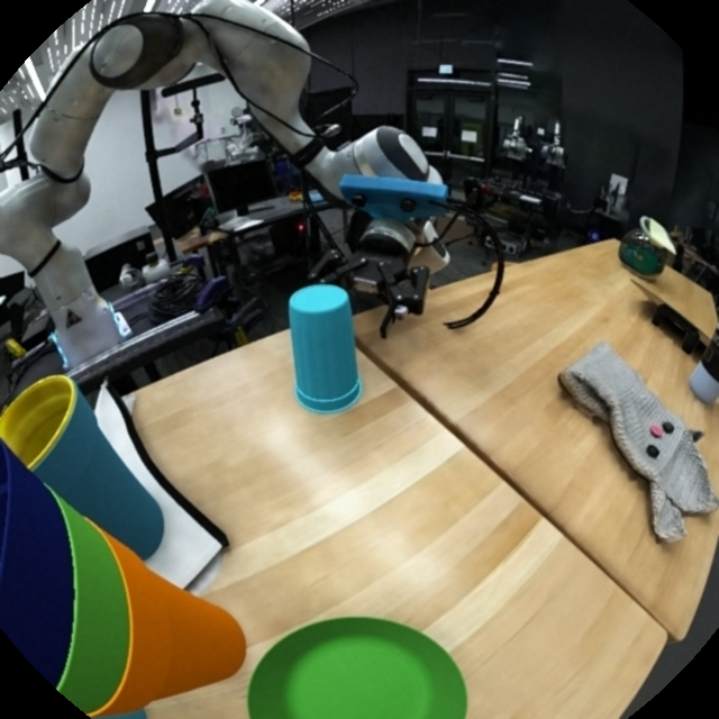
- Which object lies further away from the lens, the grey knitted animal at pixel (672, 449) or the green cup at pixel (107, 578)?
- The grey knitted animal
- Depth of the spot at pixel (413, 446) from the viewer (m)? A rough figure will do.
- 0.28 m
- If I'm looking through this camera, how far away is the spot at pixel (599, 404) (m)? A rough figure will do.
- 0.28 m
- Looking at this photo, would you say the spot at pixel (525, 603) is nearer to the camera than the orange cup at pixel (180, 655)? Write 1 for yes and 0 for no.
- 0
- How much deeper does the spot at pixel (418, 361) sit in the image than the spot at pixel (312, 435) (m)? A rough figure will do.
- 0.09 m
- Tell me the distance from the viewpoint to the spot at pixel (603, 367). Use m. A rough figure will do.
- 0.31 m
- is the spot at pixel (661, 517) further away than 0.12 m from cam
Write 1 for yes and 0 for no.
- 1
